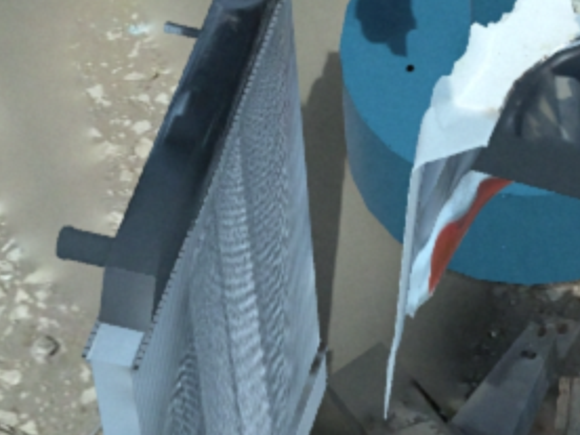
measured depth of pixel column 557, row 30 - 4.37 meters
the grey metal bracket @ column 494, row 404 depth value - 5.38 meters
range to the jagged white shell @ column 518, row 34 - 4.37 meters
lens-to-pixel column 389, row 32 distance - 5.52 meters
